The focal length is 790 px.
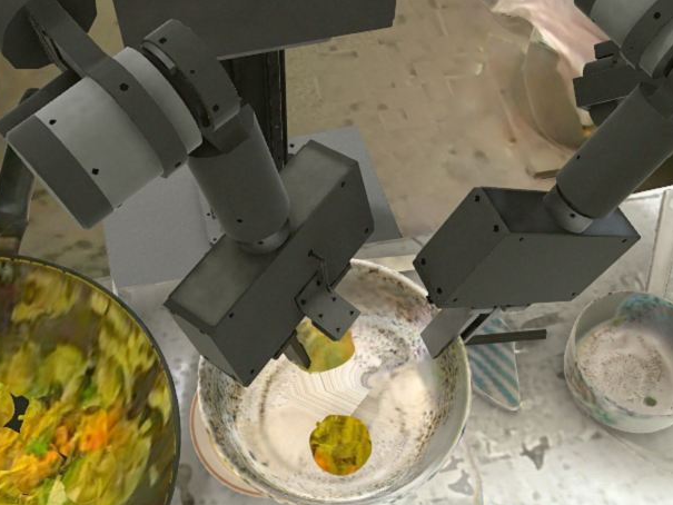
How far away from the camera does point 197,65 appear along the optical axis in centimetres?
38.2

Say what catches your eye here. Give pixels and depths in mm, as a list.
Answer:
- cooking pot (615, 346): 921 mm

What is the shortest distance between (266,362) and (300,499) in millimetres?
110

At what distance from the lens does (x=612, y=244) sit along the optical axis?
59.6cm

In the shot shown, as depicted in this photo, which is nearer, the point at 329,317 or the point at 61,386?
the point at 329,317

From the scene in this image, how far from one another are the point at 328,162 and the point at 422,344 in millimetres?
224

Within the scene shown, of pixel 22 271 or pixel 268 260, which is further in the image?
pixel 22 271

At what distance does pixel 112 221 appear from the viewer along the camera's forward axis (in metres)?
1.511

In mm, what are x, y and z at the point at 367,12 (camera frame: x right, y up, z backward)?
(33, 254, -840)

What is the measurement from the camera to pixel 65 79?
1.305 ft

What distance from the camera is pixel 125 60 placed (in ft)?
1.247

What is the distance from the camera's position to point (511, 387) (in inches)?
34.54

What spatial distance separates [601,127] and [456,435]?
0.256m

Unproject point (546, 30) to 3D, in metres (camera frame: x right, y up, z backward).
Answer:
(0.476, 0.503, -1.792)

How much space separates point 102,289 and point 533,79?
4.944ft

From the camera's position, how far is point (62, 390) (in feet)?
2.269

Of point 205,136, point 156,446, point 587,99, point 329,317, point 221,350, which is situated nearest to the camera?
point 205,136

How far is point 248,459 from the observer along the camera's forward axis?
2.094 feet
